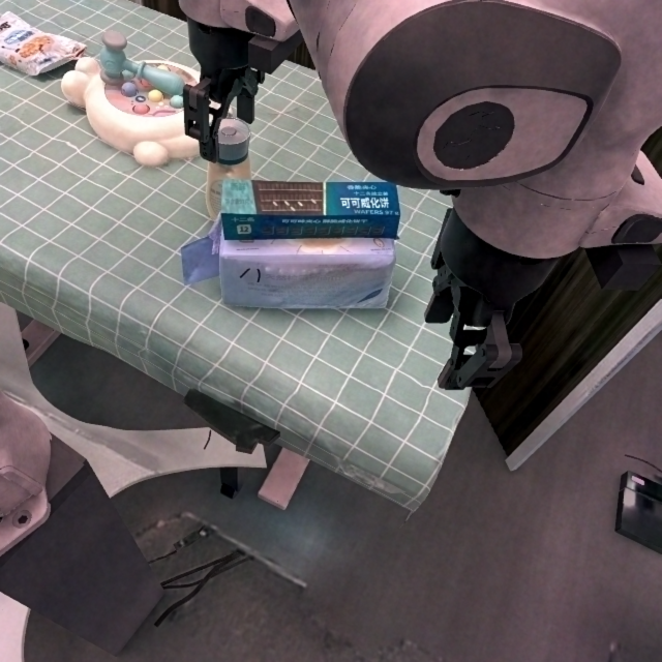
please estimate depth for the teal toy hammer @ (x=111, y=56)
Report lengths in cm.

Roughly 84.8 cm from the viewpoint.

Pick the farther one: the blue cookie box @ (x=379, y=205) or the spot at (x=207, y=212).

The spot at (x=207, y=212) is the farther one.

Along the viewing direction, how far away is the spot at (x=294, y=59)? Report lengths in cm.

Depth: 146.8 cm.

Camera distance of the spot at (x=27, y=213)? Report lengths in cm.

It's 79.2 cm away.

